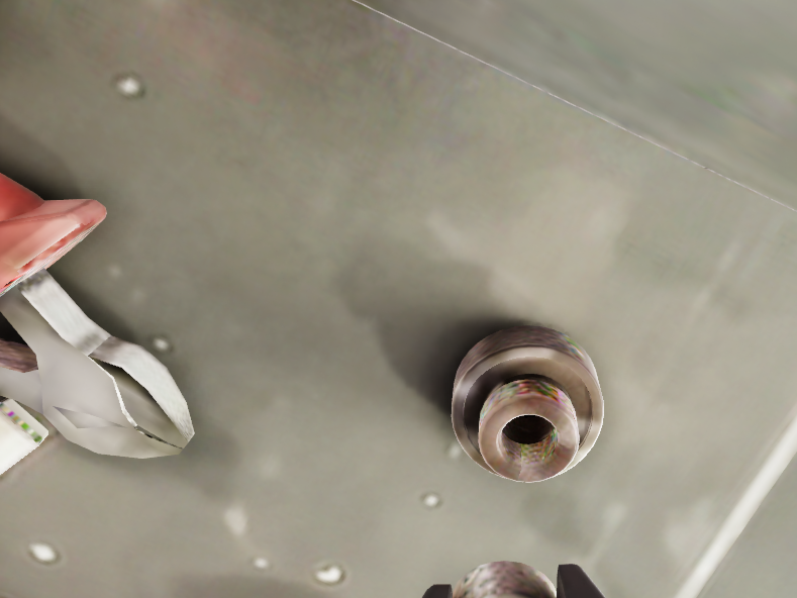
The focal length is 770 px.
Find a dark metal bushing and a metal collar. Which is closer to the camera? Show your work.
Dark metal bushing: at (560, 455), depth: about 14.5 cm
Metal collar: at (504, 591), depth: about 10.4 cm
Depths: 10.4 < 14.5
Closer: metal collar
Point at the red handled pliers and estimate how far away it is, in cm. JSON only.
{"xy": [71, 381], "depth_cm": 14.1}
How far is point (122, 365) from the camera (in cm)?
14.1
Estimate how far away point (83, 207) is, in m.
0.134
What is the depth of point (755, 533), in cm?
17.9
